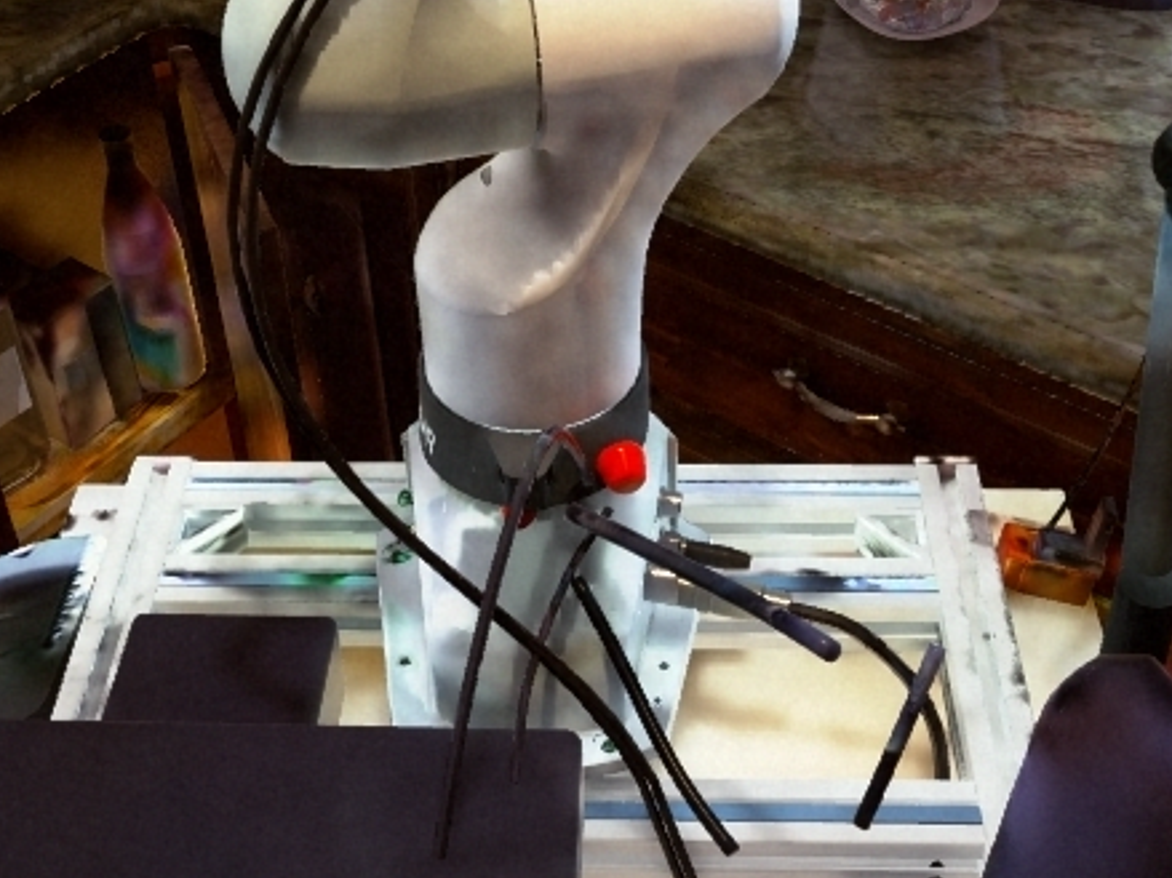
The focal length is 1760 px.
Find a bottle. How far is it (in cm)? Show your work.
Position in the image: (150, 260)
Edges: (112, 279), (183, 263)
Span in pixels = sqrt((183 - 112)^2 + (279 - 263)^2) = 73 px
Physical span: about 6.5 cm
Depth = focal length * physical span / span in pixels = 1760 * 6.5 / 73 = 156.7 cm
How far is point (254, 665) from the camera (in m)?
0.906
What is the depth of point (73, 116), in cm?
165.6
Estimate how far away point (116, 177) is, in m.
1.569
